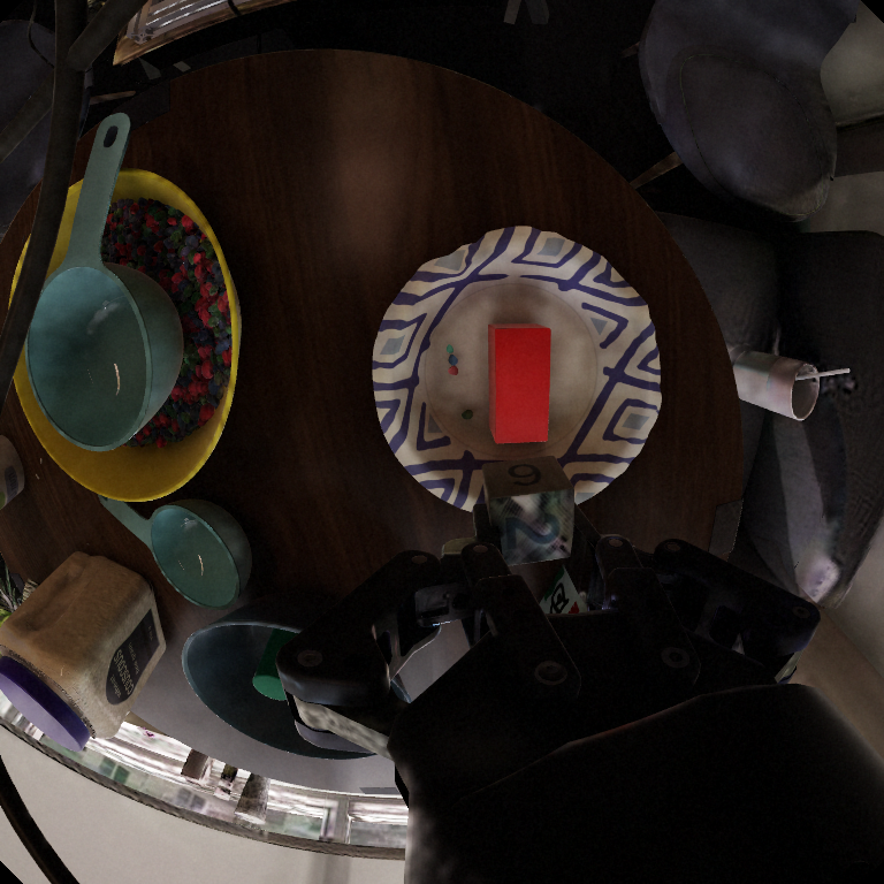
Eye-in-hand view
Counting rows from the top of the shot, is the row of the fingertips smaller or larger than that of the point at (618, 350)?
larger
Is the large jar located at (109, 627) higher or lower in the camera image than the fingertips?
lower
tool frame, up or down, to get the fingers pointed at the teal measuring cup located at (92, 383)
up
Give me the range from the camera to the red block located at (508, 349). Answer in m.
0.197 m
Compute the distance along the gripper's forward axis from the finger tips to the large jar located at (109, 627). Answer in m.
0.024 m
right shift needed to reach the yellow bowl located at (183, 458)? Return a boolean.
false
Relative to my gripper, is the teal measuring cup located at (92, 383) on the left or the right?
left
